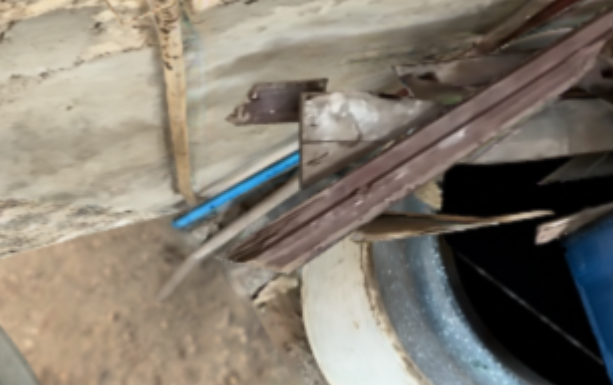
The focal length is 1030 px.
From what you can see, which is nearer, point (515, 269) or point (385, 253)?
point (515, 269)

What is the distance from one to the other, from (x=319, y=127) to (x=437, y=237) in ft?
0.72

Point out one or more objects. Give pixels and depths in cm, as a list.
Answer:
- white barrel [335, 317]: 174.6 cm
- wooden plank [305, 227]: 117.0 cm

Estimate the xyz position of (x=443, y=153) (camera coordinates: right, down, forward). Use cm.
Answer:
(16.1, -4.6, 121.6)

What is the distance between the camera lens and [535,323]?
1832mm

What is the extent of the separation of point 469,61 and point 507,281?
0.916 ft

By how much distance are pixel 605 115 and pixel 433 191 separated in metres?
0.23

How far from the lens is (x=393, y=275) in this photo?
1398mm

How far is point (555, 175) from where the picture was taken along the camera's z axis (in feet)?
4.38

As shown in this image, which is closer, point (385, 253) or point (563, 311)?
point (563, 311)

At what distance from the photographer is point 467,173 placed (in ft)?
4.32

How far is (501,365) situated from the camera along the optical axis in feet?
4.17

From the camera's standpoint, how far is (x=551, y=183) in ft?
4.37

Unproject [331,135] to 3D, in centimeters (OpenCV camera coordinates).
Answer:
(2.9, -6.6, 120.9)

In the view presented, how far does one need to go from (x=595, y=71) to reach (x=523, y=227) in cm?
21.4

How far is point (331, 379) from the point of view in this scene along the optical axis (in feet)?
6.45

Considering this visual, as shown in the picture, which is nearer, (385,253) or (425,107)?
(425,107)

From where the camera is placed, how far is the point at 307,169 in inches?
47.45
